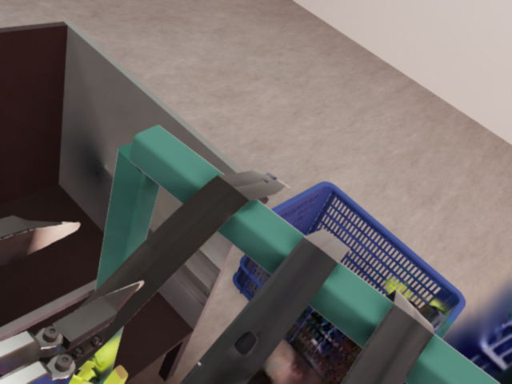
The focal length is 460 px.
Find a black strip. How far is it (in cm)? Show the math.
Pixel: (225, 361)
Opposite edges: (248, 302), (286, 333)
Apparent size = √((286 - 248)² + (333 - 302)²) = 49 px
Real size ≈ 3.1 cm
Distance from the camera = focal length × real size / apparent size = 460 × 3.1 / 49 = 29.1 cm
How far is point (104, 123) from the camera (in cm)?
105.1
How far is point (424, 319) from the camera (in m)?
0.325
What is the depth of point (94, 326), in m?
0.188
